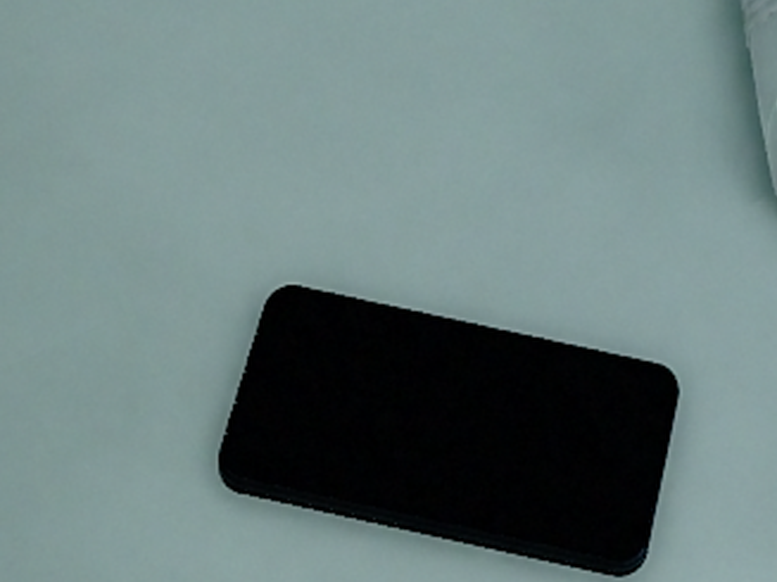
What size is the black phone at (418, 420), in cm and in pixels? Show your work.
True span ~ 15.1 cm
Edge pixels: (240, 381), (662, 475)
Span in the image = sqrt((662 - 240)**2 + (475 - 381)**2) = 432 px
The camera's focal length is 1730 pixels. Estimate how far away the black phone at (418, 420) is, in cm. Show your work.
Distance = focal length * true span / span in the image = 1730 * 15.1 / 432 = 60.5 cm
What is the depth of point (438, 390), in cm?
60.7
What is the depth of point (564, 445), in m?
0.601
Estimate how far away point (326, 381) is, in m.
0.607
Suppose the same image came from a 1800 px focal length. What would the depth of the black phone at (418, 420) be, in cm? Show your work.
Distance = focal length * true span / span in the image = 1800 * 15.1 / 432 = 62.9 cm
